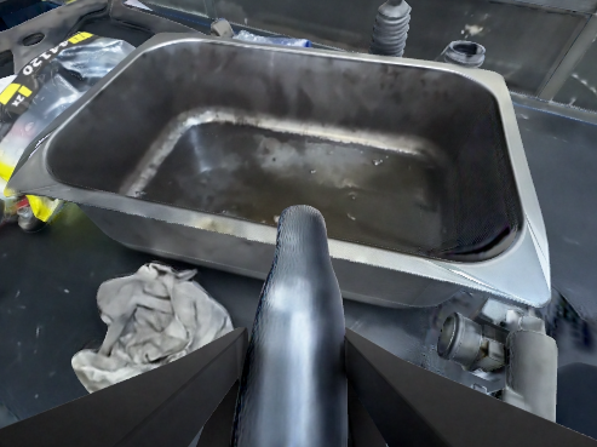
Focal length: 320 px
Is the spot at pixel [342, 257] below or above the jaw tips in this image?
above
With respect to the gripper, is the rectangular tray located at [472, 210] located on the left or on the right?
right
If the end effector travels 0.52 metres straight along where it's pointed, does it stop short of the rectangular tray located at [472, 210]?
nope
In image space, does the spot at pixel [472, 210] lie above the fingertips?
yep
